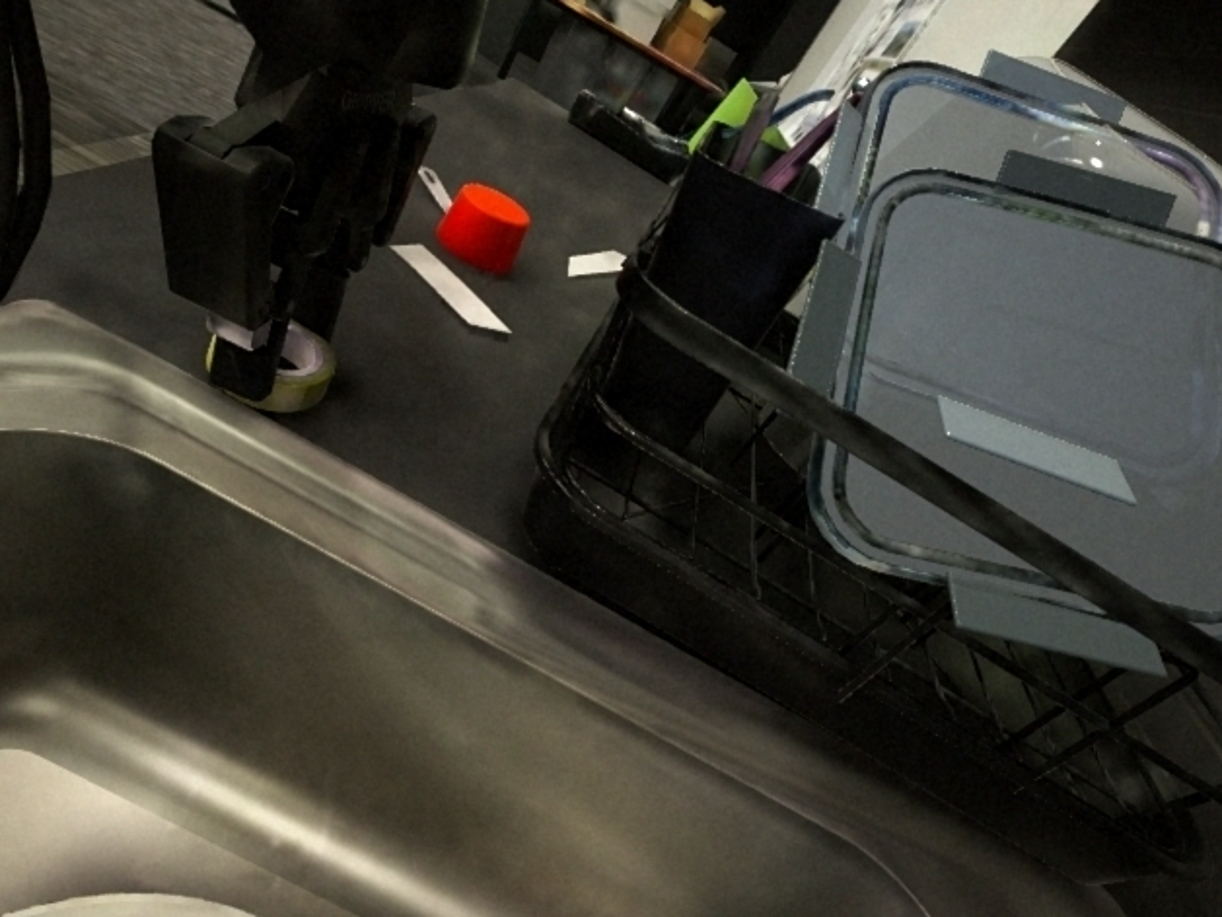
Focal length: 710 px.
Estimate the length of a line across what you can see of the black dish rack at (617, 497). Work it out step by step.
Physical size ≈ 29.7 cm
Opposite edges: (587, 345), (1213, 871)
Apparent size = √((1213 - 587)² + (871 - 345)²) = 818 px
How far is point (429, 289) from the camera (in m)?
0.410
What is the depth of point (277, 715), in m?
0.280
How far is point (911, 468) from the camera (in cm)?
19.7
